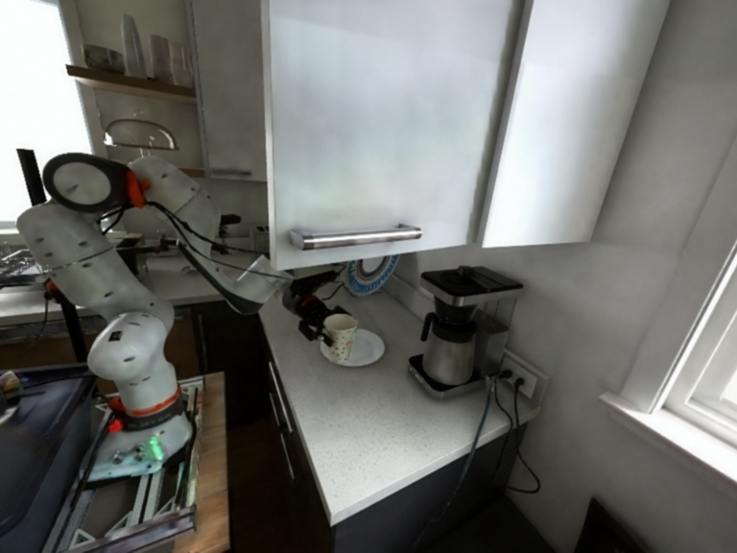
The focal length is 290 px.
> Is the surface at (245, 444) located more distant from the camera compared to the silver black coffee maker near (487, 359)?
Yes.
> Is the surface at (179, 7) located more distant from the camera compared to the speckled paper cup near (341, 349)?
Yes.
> Is the surface at (33, 541) located more distant from the camera compared to the surface at (102, 326)?
No.
> Is the steel carafe near (443, 366) located more distant from the camera compared to the surface at (421, 162)?
Yes.
